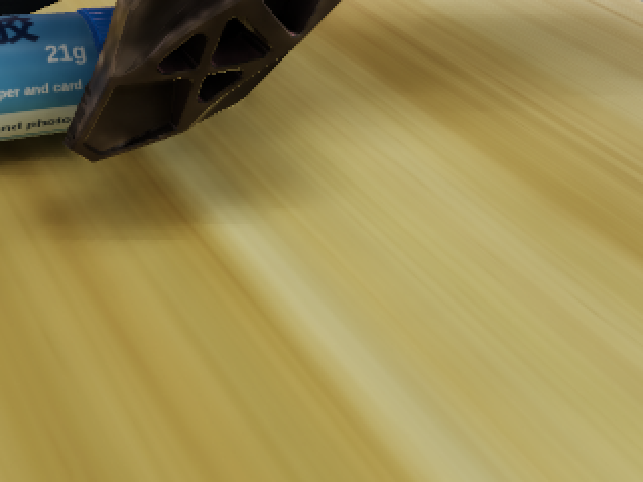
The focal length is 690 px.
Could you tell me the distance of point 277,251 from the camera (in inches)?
5.21

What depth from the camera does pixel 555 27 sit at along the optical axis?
0.26 metres

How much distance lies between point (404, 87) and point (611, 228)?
6.9cm

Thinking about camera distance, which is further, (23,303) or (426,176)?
(426,176)

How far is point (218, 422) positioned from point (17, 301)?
38 millimetres

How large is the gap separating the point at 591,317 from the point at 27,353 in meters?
0.10

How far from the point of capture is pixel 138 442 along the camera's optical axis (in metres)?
0.10

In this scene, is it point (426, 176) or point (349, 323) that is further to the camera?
point (426, 176)

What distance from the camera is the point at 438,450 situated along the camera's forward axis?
0.351 ft

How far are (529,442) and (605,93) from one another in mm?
148

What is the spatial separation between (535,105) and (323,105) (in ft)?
0.22

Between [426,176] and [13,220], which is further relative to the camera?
[426,176]

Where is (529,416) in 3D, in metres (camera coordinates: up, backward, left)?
(-0.027, -0.115, -0.033)

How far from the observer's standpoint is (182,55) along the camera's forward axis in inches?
4.50

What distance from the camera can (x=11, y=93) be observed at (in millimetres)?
125

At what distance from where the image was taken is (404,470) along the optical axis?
103 millimetres

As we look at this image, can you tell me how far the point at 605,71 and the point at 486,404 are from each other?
0.17m

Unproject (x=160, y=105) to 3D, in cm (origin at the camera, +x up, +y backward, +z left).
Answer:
(2.5, -12.1, 2.9)

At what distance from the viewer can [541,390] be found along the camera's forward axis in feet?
0.39

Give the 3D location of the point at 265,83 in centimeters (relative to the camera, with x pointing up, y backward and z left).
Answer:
(4.3, -18.1, 1.5)

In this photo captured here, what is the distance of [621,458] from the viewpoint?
11.3 cm
